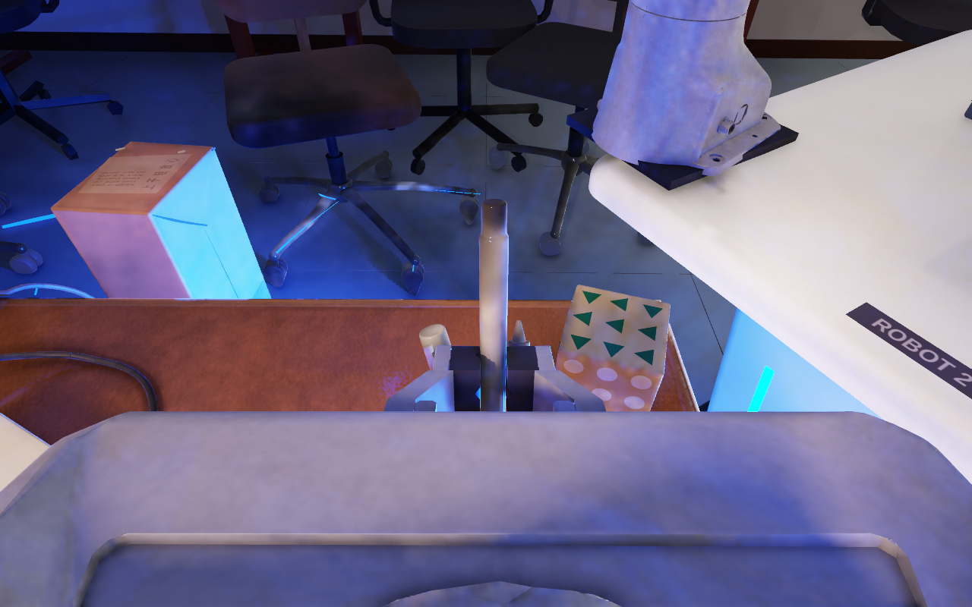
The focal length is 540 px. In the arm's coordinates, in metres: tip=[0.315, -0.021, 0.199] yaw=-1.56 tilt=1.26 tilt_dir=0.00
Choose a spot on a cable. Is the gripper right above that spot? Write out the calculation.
Cable: pixel (55, 355)
Spot straight below the gripper: (487, 524)
Gap right in the picture ~ -0.280 m
Gap up in the picture ~ 0.111 m
Picture right, in the arm's axes = (cos(yaw), sin(yaw)) = (cos(-1.56), sin(-1.56)) = (0.011, -1.000)
Picture up, in the arm's axes = (-sin(yaw), cos(yaw)) = (1.000, 0.011)
Move = gap right * picture right + gap up * picture up = -0.280 * (0.011, -1.000) + 0.111 * (1.000, 0.011) = (0.108, 0.281) m
Goal = tip + move = (0.315, -0.021) + (0.108, 0.281) = (0.423, 0.260) m
Distance to move = sqrt(0.108**2 + 0.281**2) = 0.301 m
Lined up (within 0.02 m)? 0.301 >= 0.02, so no
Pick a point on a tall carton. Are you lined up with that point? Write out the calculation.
Tall carton: pixel (127, 218)
Spot straight below the gripper: (487, 524)
Gap right in the picture ~ -0.289 m
Gap up in the picture ~ 0.244 m
Picture right, in the arm's axes = (cos(yaw), sin(yaw)) = (cos(-1.56), sin(-1.56)) = (0.011, -1.000)
Picture up, in the arm's axes = (-sin(yaw), cos(yaw)) = (1.000, 0.011)
Move = gap right * picture right + gap up * picture up = -0.289 * (0.011, -1.000) + 0.244 * (1.000, 0.011) = (0.241, 0.292) m
Goal = tip + move = (0.315, -0.021) + (0.241, 0.292) = (0.556, 0.271) m
Distance to move = sqrt(0.241**2 + 0.292**2) = 0.379 m
Lined up (within 0.02 m)? 0.379 >= 0.02, so no
